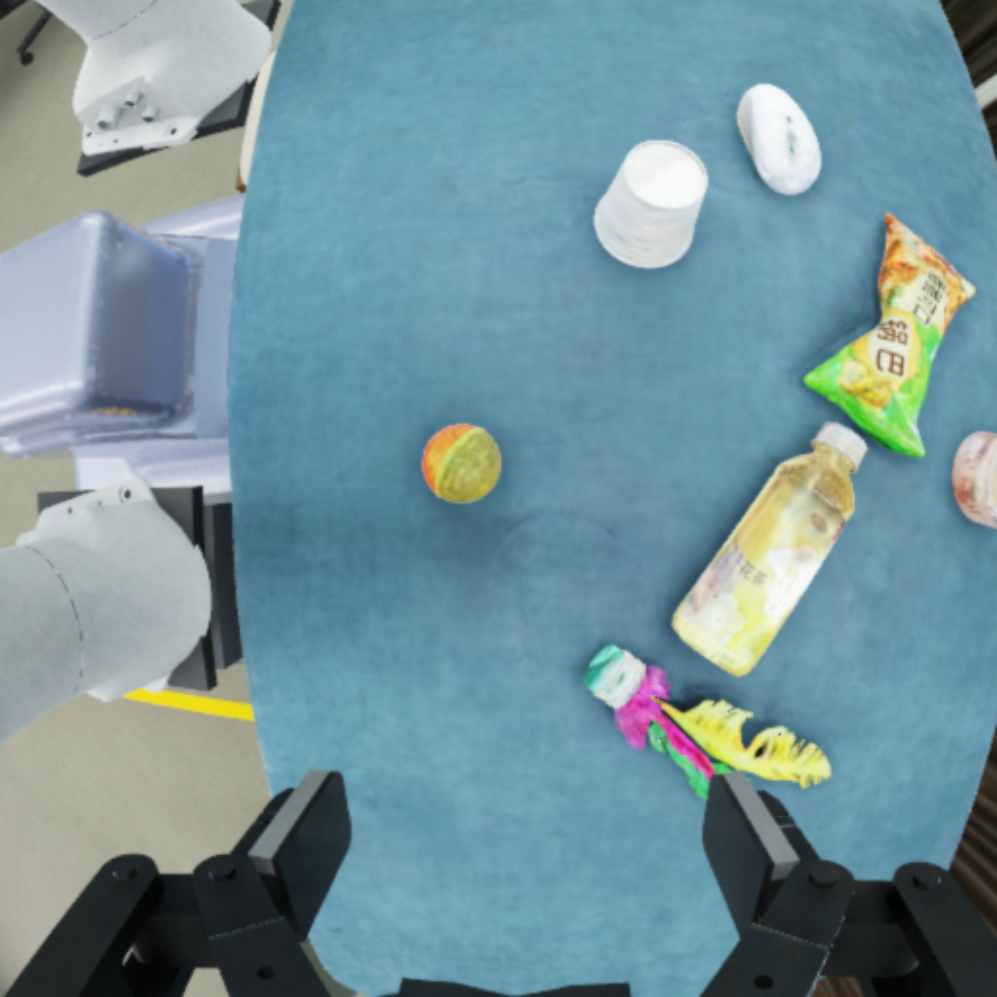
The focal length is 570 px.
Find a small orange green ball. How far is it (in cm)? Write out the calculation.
Pixel: (475, 467)
Edges: (433, 435), (489, 491)
Size in the image = √((489 - 433)² + (491 - 435)²) = 79 px
Physical size ≈ 5.2 cm
Depth = focal length × physical size / size in the image = 570 × 5.2 / 79 = 37.5 cm
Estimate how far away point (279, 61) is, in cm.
33.4
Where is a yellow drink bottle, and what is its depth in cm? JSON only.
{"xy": [757, 599], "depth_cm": 35.2}
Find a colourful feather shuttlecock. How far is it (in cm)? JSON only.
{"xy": [621, 693], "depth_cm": 38.7}
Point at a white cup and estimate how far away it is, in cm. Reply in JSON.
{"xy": [642, 229], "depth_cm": 32.1}
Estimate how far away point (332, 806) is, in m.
0.112
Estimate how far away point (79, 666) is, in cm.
26.4
